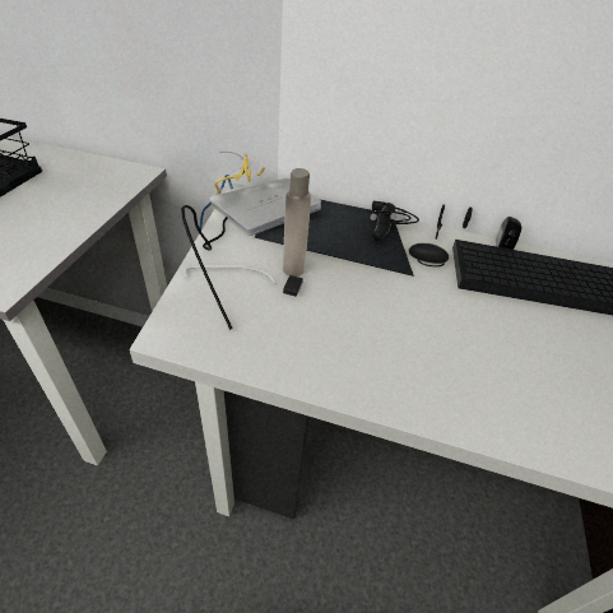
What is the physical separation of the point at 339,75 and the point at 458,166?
0.332 metres

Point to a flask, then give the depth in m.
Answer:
(302,198), 0.801 m

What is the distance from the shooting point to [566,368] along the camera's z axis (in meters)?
0.812

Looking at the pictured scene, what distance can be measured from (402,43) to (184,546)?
1.353 m

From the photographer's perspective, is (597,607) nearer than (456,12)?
No

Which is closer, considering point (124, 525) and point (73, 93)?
point (73, 93)

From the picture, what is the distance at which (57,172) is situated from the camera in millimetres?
1171

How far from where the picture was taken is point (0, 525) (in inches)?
49.01

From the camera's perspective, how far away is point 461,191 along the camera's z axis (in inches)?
40.91

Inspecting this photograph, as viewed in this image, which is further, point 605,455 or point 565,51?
point 565,51

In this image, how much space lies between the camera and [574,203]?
989mm

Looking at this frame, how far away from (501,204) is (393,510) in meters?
0.927

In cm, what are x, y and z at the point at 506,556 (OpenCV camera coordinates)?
(56.1, 69.9, 130.2)

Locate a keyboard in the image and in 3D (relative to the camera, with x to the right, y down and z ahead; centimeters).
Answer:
[514,279], at (43.1, -5.8, 93.5)

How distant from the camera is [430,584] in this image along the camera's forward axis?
1237mm

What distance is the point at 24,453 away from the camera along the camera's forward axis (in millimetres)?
1392

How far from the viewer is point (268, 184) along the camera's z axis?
1.110m

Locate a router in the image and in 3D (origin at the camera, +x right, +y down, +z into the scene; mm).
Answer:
[251, 212], at (-132, -226, 1042)

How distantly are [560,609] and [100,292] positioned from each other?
172.3 centimetres

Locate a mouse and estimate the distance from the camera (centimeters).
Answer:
(430, 251), 98.5 centimeters

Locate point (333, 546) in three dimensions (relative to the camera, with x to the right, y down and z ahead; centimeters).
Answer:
(7.3, 66.9, 128.2)
